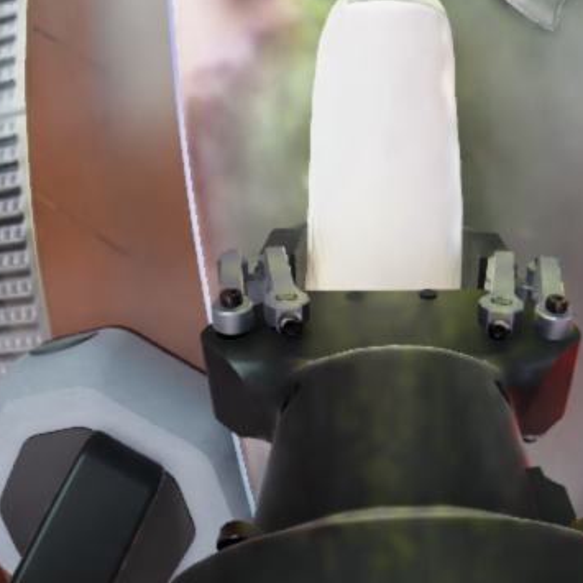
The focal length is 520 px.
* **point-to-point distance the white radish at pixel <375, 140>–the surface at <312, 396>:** 4.7 inches.
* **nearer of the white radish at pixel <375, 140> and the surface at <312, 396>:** The surface at <312, 396>.
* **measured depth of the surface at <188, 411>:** 32.5 inches.
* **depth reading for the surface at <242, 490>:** 32.6 inches.
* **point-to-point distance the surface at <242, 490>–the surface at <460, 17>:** 30.3 inches.
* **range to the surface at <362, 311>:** 5.2 inches.
